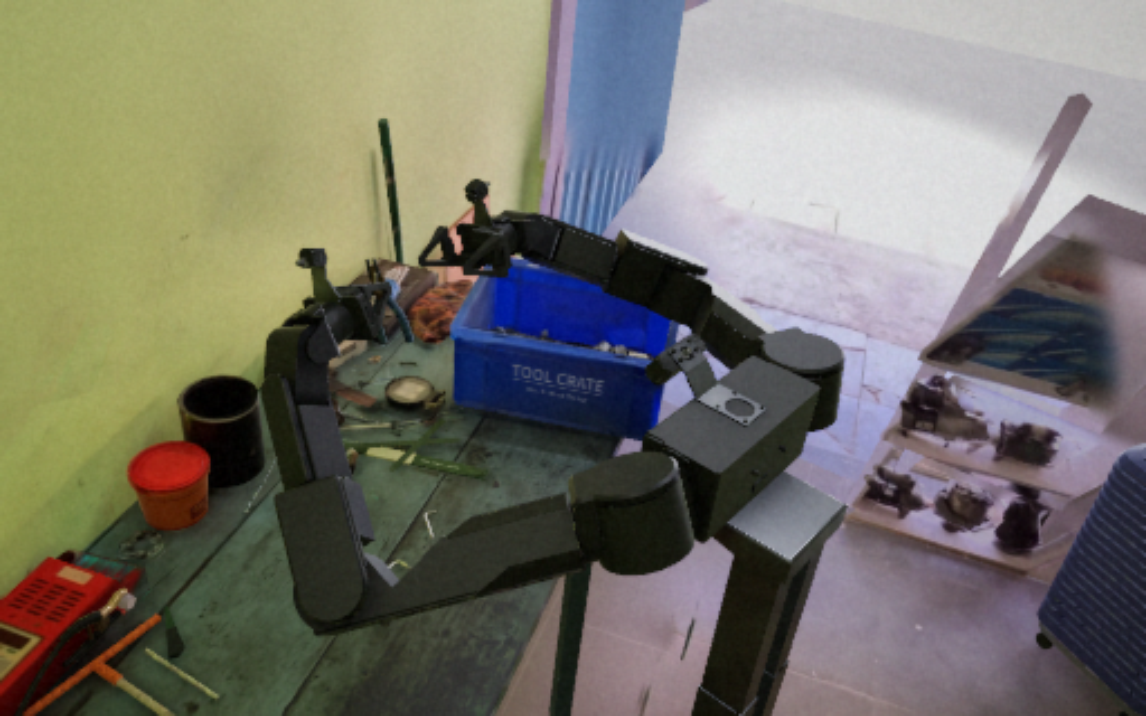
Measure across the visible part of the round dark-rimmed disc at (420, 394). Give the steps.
Actual span: about 10.5 cm
Opposite edges: (384, 394), (442, 394)
Apparent span = 442 - 384 = 58 px
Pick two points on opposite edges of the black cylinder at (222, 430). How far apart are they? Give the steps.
Actual span: about 18.5 cm
Opposite edges: (214, 376), (232, 487)
Apparent span = sqrt((232 - 214)^2 + (487 - 376)^2) = 112 px
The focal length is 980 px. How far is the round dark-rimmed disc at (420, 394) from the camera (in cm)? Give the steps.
Depth = focal length * actual span / apparent span = 980 * 10.5 / 58 = 177.4 cm
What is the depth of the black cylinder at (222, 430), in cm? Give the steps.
Depth = focal length * actual span / apparent span = 980 * 18.5 / 112 = 161.9 cm
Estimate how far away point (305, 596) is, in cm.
112.2
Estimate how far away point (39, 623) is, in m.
1.274
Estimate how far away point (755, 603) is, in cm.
130.0
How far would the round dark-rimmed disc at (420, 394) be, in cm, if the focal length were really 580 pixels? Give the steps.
Depth = focal length * actual span / apparent span = 580 * 10.5 / 58 = 105.0 cm
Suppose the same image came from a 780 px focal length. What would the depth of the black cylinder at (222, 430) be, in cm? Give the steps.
Depth = focal length * actual span / apparent span = 780 * 18.5 / 112 = 128.8 cm
